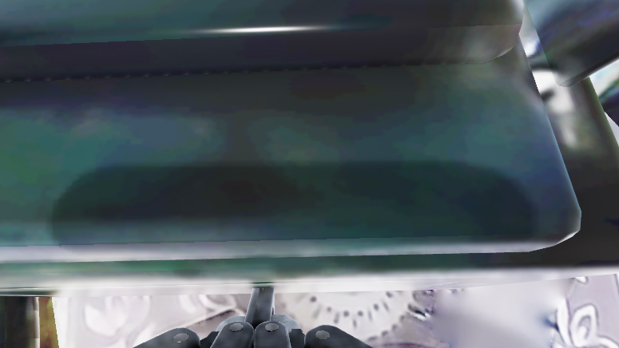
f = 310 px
Input: Estimate the camera's range to point (469,16).
(A) 9.4 cm
(B) 4.6 cm
(C) 2.2 cm
(D) 19.4 cm
Output: A
Input: What distance separates point (474,254) from the camera?
(A) 16.0 cm
(B) 10.0 cm
(C) 25.6 cm
(D) 6.3 cm
Output: B
Input: Work out how far point (274,29) is from the camera's viewpoint.
(A) 4.7 cm
(B) 9.2 cm
Output: B
Input: what is distance of point (477,92) to the camera
(A) 14.8 cm
(B) 4.6 cm
(C) 6.8 cm
(D) 10.1 cm
Output: D
